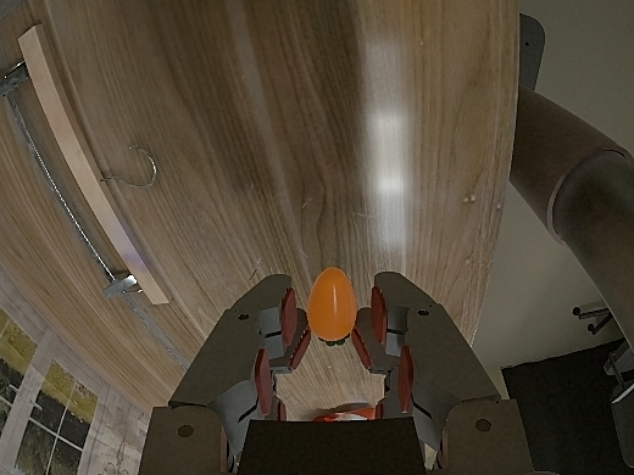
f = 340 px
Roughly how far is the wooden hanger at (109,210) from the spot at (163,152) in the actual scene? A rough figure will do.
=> approx. 9 cm
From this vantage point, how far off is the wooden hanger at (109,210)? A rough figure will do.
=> approx. 31 cm
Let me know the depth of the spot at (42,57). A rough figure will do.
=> approx. 21 cm
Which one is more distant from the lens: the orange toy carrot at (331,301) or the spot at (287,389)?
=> the spot at (287,389)
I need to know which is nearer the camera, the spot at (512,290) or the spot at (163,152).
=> the spot at (163,152)
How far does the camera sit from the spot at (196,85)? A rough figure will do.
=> approx. 25 cm
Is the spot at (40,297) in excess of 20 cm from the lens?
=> yes
